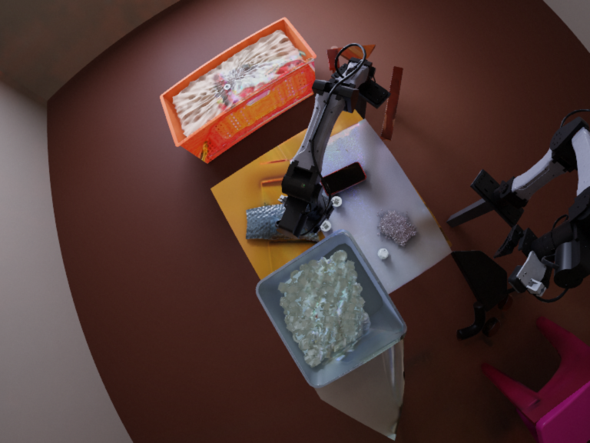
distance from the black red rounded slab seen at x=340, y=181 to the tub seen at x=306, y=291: 35.2 centimeters
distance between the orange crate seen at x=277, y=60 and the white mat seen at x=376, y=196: 85.3 centimeters
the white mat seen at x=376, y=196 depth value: 91.3 centimeters
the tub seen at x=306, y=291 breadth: 30.0 centimeters
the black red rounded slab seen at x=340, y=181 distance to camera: 92.2 centimeters
